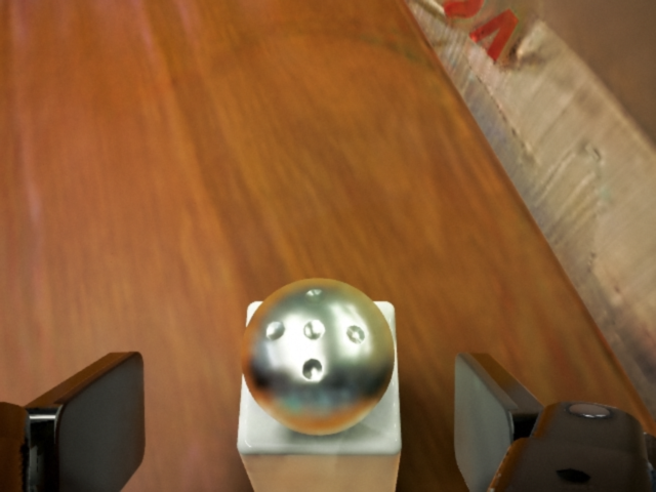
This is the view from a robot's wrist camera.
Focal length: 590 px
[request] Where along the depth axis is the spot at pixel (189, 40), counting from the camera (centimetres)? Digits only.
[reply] 23.1
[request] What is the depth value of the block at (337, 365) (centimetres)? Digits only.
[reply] 8.7
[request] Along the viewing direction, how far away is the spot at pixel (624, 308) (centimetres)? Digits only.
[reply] 19.4
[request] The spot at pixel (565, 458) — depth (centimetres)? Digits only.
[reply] 4.8
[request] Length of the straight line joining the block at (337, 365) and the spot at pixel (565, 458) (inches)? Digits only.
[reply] 1.7
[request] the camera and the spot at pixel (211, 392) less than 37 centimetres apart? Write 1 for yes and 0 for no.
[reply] 1
